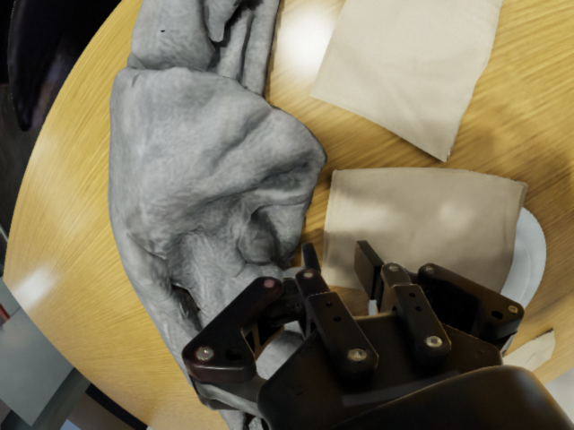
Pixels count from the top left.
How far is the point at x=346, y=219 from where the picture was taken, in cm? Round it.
Estimated at 19cm.
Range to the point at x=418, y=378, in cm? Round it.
I'd say 6cm.
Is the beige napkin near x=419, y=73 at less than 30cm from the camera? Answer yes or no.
yes
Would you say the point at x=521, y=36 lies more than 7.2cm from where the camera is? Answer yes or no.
yes
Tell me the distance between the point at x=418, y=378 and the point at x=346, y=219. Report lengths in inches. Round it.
Somewhere around 5in.
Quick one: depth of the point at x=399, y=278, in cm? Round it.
11cm, roughly.
